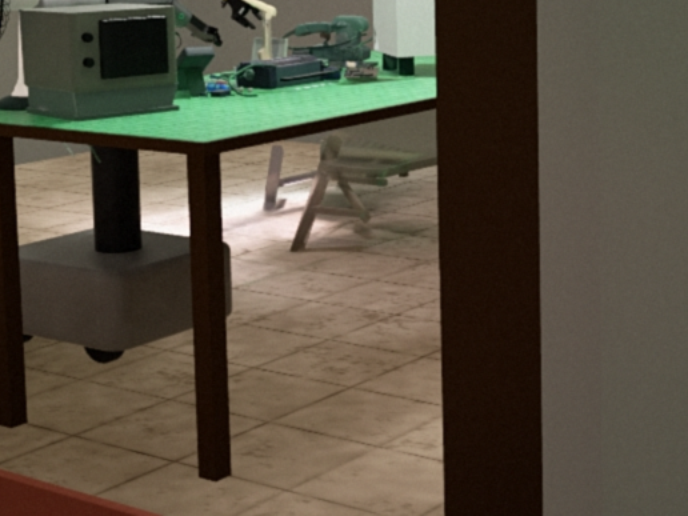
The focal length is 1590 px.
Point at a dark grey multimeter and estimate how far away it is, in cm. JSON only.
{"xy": [194, 76], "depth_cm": 392.4}
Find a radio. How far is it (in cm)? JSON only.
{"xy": [310, 68], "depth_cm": 414.9}
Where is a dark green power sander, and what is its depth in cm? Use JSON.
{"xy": [356, 27], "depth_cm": 451.6}
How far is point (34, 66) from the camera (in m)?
3.616
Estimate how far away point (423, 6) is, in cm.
420.3
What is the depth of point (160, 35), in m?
3.598
